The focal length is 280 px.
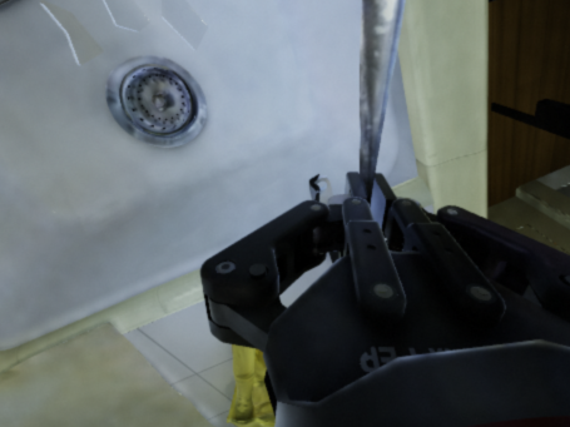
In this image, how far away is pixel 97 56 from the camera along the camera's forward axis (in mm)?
327

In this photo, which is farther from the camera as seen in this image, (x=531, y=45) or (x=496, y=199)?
(x=496, y=199)

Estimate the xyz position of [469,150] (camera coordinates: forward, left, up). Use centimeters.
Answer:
(23.2, -16.7, 5.7)

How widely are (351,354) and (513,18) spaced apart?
4.988 feet

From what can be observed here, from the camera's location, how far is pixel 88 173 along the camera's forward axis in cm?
40.1

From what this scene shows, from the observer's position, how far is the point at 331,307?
0.08 m

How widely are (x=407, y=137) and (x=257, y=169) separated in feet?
0.67

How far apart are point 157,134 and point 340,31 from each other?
0.878 feet

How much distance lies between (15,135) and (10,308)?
0.20 meters

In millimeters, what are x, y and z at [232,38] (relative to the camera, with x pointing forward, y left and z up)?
(325, 60, 209)

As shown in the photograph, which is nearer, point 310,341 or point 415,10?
point 310,341

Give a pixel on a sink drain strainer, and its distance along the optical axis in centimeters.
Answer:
(165,89), 37.1 centimeters

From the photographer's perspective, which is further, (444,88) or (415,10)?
(444,88)

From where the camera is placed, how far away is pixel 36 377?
1.071 ft

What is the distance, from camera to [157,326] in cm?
31.7

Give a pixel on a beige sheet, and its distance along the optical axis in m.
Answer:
[107,387], 0.358 m

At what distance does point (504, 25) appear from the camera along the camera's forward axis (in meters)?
0.99

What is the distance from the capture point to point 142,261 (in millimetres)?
338

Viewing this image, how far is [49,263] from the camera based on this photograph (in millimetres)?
390

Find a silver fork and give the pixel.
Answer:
(385, 26)
